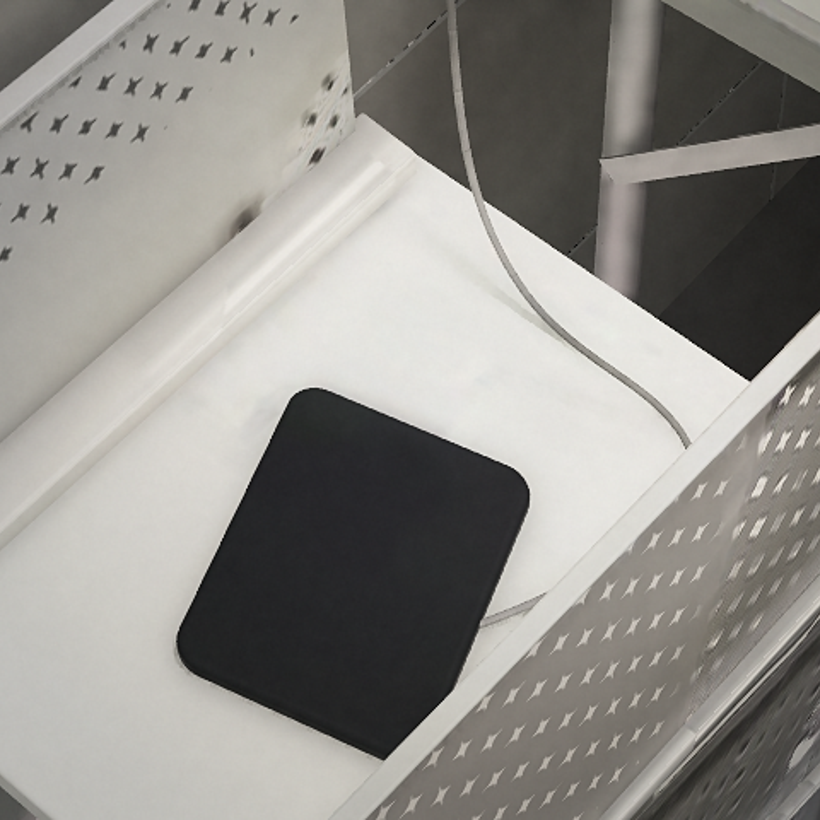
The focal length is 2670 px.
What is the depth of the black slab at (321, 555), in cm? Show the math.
Real size: about 11.8 cm
Opposite edges: (232, 515), (479, 628)
Size in the image = sqrt((479 - 232)^2 + (628 - 515)^2) = 272 px
Depth = focal length * real size / size in the image = 2670 * 11.8 / 272 = 115.8 cm
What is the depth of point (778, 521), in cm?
104.1
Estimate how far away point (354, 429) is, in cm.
115.3
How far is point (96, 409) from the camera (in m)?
1.157
